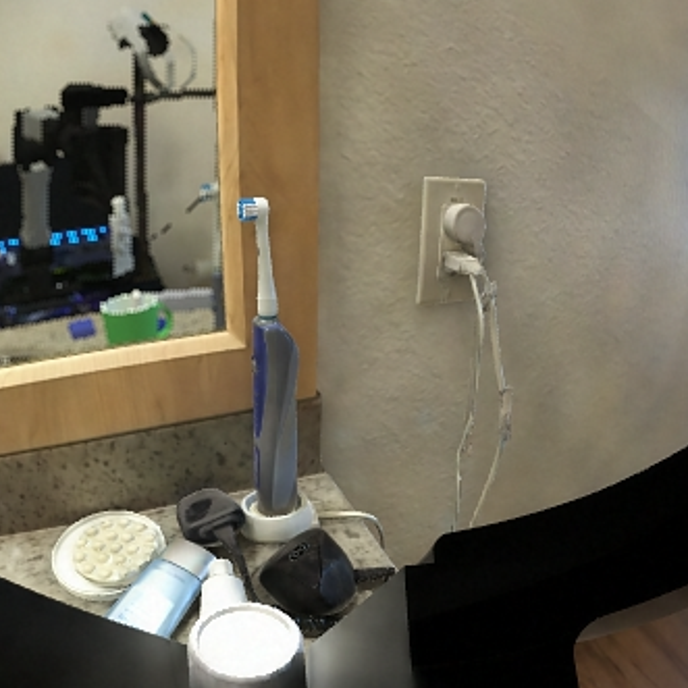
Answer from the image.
The real-world distance between the point at column 267, row 568 and the electric toothbrush at column 275, row 462 is approximately 8 centimeters.
The z-distance from the camera to the point at column 115, row 348 is 34 centimeters.
Measured in 3D, the distance from the round soap dish at column 63, row 545 to the point at column 678, row 634 is 161 centimeters.
The straight-line distance between the point at column 354, row 348 and the point at column 618, row 260 is 38 centimeters.
The estimated distance from the point at column 42, row 119 to the point at column 115, row 348 is 17 centimeters.
